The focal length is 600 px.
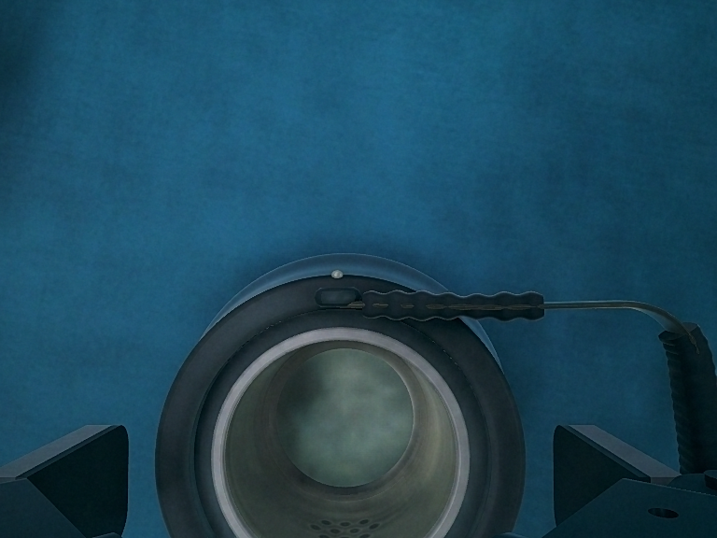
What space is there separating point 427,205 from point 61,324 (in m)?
0.121

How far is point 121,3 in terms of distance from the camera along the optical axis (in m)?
0.194

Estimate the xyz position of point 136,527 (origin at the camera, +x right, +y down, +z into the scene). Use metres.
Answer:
(-0.069, 0.080, 0.187)

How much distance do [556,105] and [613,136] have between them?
21 mm

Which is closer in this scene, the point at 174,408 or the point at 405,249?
the point at 174,408

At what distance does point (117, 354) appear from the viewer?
0.189 metres

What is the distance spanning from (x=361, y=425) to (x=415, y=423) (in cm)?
1.6

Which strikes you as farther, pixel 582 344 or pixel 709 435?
pixel 582 344

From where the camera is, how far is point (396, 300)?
0.405 feet

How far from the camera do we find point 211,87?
193 mm

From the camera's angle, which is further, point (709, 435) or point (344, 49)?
point (344, 49)

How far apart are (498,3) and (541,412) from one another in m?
0.131

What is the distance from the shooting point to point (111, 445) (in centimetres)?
11.3

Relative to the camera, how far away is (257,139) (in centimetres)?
19.2

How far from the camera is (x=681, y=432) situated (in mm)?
117

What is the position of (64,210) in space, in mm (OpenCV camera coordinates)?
(-93, -18, 191)

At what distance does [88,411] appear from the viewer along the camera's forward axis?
0.188m
